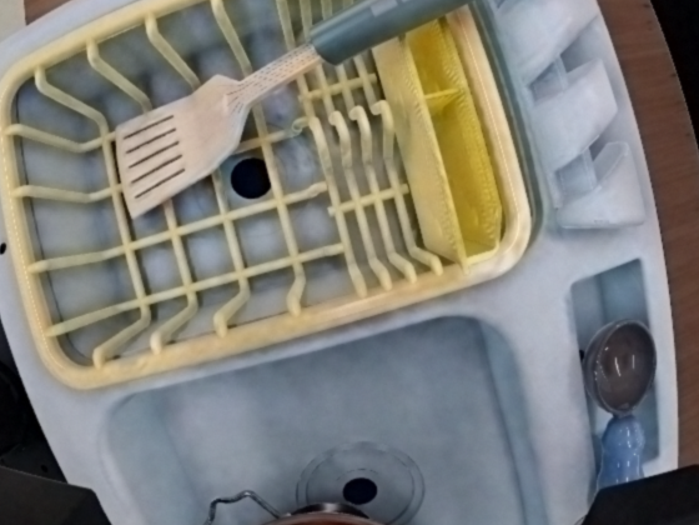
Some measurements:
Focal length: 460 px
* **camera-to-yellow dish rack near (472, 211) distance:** 15.7 cm
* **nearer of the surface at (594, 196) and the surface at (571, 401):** the surface at (594, 196)
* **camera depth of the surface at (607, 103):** 12.6 cm
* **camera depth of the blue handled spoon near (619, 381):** 16.1 cm
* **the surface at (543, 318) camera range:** 15.1 cm
